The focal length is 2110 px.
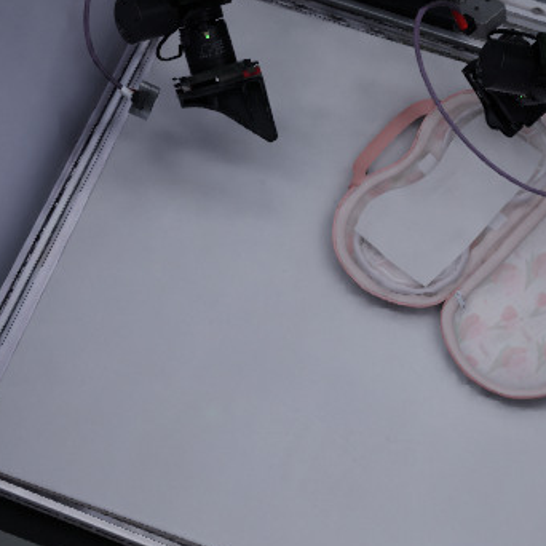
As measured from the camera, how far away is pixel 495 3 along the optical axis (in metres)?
2.447

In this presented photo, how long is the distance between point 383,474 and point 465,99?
489mm

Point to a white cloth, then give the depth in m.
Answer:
(403, 227), 2.511 m

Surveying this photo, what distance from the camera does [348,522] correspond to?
238.9 centimetres

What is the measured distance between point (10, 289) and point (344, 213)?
423 millimetres

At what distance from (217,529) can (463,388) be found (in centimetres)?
32.7

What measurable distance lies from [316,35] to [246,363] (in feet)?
1.501

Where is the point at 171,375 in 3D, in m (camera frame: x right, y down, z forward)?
(-0.119, 0.120, 2.480)

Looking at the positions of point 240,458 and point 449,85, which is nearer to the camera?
point 240,458

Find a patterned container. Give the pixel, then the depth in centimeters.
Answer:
[495,315], 248.0 centimeters

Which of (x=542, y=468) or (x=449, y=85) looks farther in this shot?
(x=449, y=85)

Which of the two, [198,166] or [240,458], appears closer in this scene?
[240,458]

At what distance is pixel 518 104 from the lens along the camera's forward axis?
8.062ft

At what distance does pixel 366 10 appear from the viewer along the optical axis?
8.811 feet

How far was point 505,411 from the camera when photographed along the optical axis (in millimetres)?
2436

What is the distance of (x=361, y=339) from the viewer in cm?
248.6

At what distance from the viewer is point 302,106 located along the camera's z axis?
8.625 feet

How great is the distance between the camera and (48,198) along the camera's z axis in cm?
264.1

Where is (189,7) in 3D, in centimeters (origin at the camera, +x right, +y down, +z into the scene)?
(-9.7, -30.7, 243.6)
